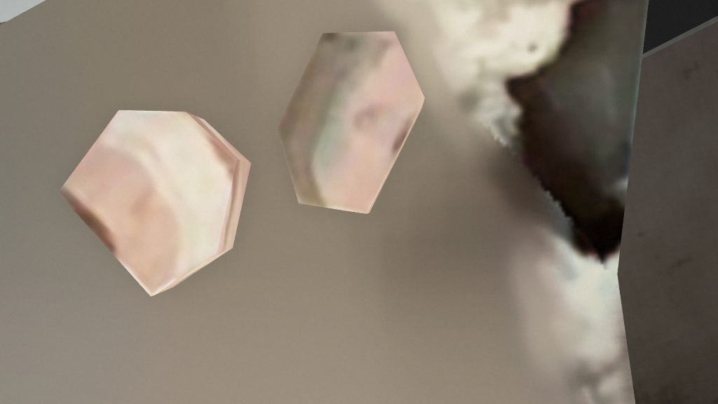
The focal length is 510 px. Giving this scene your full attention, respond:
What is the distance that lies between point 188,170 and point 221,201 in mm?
13

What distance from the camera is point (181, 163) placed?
0.479ft

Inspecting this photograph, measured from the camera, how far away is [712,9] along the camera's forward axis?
229mm

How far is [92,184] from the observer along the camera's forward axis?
0.148 meters

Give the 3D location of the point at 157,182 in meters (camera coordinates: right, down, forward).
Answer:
(-0.058, -0.006, 0.147)

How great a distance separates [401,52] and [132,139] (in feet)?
0.266

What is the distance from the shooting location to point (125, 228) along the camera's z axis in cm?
14.7

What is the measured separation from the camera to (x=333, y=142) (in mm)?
143

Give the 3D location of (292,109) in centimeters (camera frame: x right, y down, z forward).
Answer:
(-1.9, -2.6, 14.4)

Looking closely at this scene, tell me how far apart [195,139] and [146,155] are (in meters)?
0.015

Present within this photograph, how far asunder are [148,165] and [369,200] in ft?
0.213

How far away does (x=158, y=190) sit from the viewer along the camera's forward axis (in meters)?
0.146

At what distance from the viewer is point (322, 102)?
14.3cm

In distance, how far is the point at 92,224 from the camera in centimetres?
14.8

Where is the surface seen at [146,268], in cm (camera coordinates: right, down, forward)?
(-6.2, 1.9, 14.7)

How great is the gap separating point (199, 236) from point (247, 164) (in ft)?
0.087

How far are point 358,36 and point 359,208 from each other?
48 millimetres

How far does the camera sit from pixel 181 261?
0.146 metres
